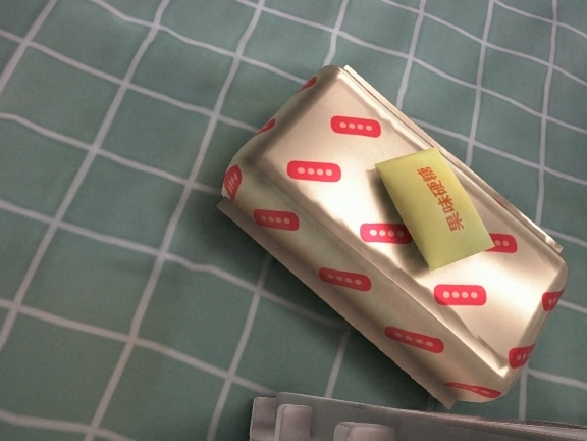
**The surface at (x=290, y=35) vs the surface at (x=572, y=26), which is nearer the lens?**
The surface at (x=290, y=35)

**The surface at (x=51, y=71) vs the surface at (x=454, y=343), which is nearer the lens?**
The surface at (x=454, y=343)

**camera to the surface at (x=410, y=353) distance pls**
0.208 m

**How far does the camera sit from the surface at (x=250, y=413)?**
0.201 m

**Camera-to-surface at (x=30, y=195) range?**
0.210 m

